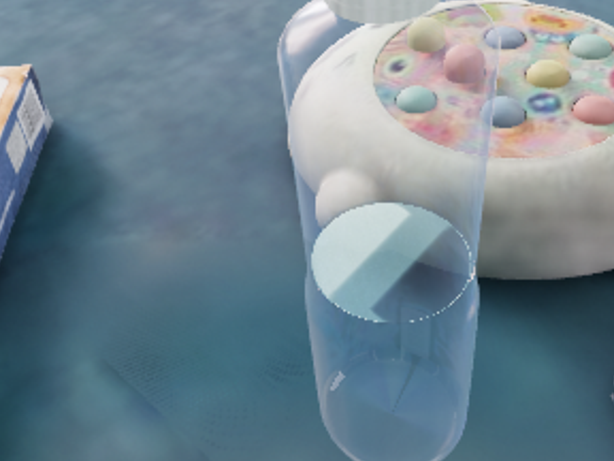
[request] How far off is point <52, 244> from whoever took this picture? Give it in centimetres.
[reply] approx. 46.2 centimetres
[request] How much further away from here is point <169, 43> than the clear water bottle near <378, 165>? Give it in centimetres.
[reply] approx. 36.9 centimetres
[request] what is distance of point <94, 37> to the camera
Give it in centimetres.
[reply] approx. 60.8 centimetres
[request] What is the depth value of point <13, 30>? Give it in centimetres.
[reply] approx. 62.5 centimetres
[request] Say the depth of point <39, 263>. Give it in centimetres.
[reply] approx. 45.2 centimetres
